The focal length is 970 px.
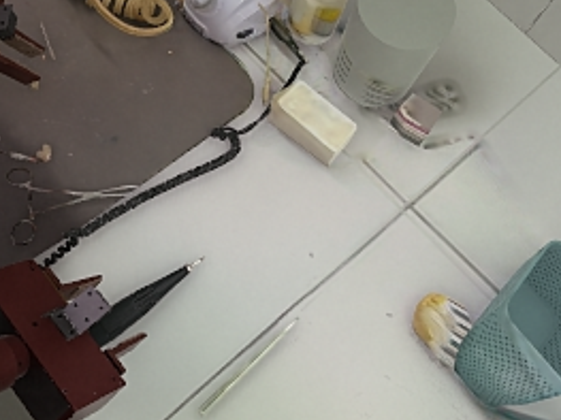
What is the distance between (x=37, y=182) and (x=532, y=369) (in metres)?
0.521

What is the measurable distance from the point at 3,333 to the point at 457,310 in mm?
460

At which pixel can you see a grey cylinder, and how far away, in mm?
(410, 9), 978 mm

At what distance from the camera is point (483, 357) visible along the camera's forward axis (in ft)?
3.194

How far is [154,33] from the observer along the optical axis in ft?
3.386

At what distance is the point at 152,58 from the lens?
3.496 ft

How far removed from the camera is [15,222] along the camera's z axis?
97.9 cm

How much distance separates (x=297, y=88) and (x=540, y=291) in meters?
0.325

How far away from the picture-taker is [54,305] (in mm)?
829

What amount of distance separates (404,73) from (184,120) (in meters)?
0.234

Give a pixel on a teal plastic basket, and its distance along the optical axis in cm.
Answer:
[510, 357], 95.7 cm

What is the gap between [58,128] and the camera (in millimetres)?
1020

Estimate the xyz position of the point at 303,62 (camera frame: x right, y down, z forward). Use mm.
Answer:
(24, -160, 1069)

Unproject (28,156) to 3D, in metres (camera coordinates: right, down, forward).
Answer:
(-0.266, -0.057, 1.005)

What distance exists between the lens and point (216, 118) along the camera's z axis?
1.053m

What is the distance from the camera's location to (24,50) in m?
0.988

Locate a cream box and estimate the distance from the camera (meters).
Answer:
[306, 126], 1.023 meters
